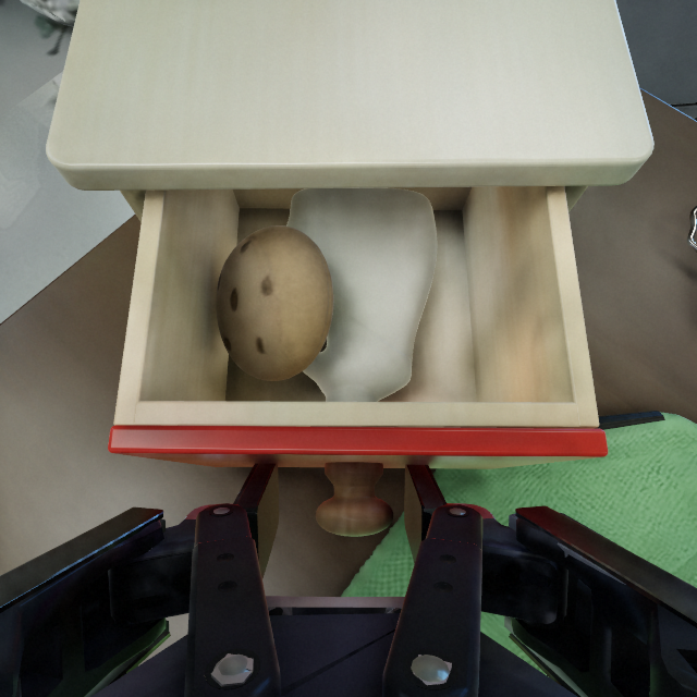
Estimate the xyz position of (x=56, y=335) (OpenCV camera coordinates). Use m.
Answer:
(-0.132, -0.006, 0.219)

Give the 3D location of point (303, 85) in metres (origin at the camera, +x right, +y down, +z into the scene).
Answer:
(-0.012, -0.068, 0.125)

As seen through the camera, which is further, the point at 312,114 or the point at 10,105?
the point at 10,105

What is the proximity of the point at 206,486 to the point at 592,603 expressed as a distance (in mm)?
149

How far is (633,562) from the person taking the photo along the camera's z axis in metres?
0.092

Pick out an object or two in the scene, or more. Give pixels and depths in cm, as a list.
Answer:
- spotted potato (272, 316): 15.4 cm

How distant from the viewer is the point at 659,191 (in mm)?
250

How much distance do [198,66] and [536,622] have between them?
158mm

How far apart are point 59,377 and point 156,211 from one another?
0.407 ft

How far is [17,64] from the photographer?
1206mm

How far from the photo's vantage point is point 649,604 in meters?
0.081

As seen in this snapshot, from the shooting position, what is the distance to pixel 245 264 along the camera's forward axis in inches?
6.35

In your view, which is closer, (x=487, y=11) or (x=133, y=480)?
(x=487, y=11)

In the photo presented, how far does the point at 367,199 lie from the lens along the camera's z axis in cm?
18.6

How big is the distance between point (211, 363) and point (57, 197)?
1135mm

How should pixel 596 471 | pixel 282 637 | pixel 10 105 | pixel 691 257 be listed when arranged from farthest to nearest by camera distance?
pixel 10 105
pixel 691 257
pixel 596 471
pixel 282 637

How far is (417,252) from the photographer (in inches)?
7.20

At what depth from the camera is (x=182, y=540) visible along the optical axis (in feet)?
0.370
